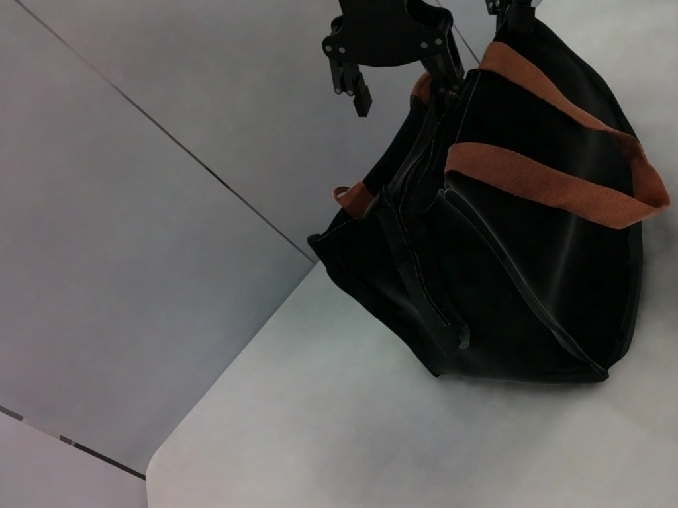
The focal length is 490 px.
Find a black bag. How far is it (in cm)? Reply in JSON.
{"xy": [488, 286], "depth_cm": 31.8}
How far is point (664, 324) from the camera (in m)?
0.336
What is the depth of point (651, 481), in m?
0.284
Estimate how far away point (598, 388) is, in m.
0.339
